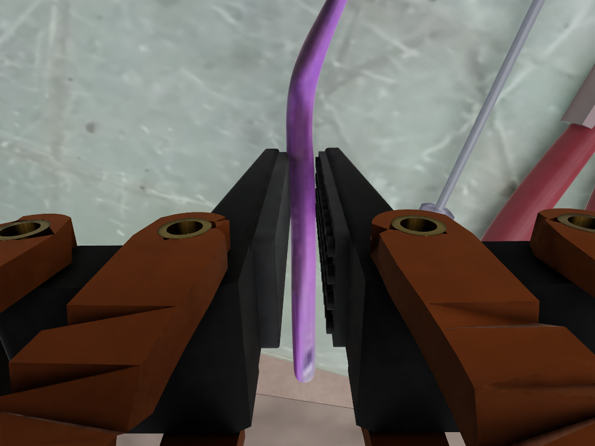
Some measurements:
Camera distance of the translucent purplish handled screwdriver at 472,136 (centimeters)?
Somewhere near 13.8 centimeters.

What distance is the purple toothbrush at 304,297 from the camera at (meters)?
Roughly 0.120 meters.

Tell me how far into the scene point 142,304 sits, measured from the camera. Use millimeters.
Its depth is about 28 millimeters.

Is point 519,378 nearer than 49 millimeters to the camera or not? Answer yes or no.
Yes.

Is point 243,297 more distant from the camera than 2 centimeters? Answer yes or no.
Yes.

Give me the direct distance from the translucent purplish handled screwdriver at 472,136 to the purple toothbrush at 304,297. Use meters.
They're about 0.088 meters apart.

